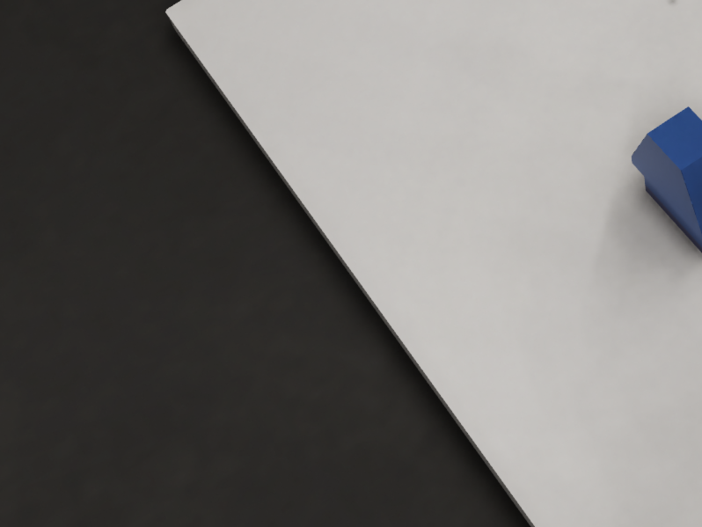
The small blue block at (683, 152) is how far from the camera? Around 26 centimetres.
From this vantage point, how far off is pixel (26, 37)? About 35 centimetres.
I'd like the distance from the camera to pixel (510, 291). About 29 centimetres from the camera.
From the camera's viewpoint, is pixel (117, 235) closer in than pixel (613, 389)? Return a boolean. False
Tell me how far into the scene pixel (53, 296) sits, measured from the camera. 32 centimetres or so.
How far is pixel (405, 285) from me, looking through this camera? Around 29 centimetres.
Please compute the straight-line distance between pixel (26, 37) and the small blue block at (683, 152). I'd say 16 centimetres.
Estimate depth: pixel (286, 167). Around 31 centimetres.
